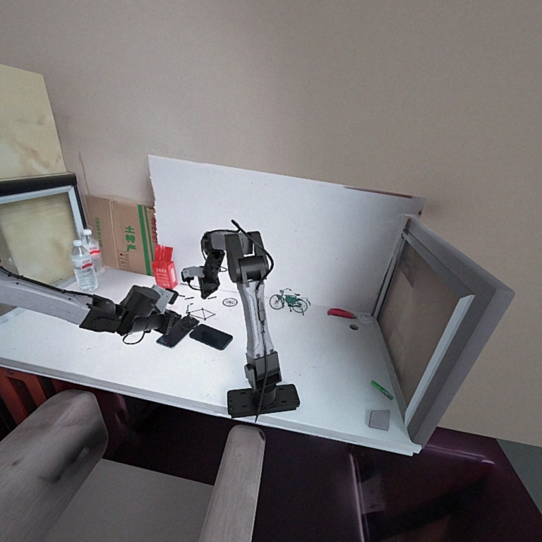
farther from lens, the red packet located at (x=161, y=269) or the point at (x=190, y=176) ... The red packet located at (x=161, y=269)
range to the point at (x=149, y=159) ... 1.020 m
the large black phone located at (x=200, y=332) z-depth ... 0.960 m
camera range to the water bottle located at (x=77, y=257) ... 1.067 m
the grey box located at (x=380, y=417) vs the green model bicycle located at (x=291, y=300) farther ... The green model bicycle
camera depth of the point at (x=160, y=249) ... 1.179 m
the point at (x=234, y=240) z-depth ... 0.642 m
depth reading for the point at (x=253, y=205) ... 1.032 m
